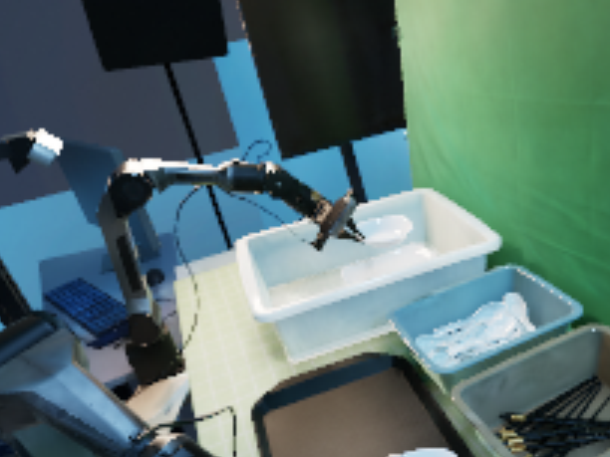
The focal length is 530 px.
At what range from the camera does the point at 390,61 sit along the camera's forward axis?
1586 millimetres

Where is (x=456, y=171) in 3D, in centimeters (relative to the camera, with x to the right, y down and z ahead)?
(36.4, -12.6, 122.1)

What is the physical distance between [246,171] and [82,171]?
1084 mm

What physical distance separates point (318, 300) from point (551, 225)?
1.489 feet

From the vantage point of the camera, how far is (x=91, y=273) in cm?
195.9

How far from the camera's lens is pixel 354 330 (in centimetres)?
105.3

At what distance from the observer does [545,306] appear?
925 mm

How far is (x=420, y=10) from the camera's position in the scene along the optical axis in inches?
47.11

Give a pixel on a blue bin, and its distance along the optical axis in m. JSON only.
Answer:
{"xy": [494, 288], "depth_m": 1.019}

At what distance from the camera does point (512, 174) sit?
998mm

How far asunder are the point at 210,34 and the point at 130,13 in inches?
7.65

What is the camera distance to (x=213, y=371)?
43.31 inches

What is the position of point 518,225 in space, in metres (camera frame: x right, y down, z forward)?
(0.442, -0.002, 1.025)

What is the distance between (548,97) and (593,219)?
21.3 centimetres

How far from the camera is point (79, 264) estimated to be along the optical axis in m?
2.06
